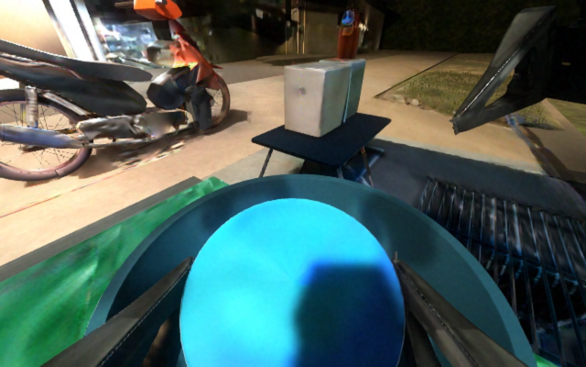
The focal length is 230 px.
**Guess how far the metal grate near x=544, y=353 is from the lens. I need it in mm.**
684 mm.

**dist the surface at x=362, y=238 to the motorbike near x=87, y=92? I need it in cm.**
Close to 194.9 cm.

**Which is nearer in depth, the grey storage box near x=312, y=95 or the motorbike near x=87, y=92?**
That would be the grey storage box.

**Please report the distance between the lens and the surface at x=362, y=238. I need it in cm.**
Depth: 10.2 cm.

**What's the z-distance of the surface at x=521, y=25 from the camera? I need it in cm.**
Around 13.8 cm.

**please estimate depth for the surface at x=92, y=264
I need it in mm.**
I'd say 247 mm.

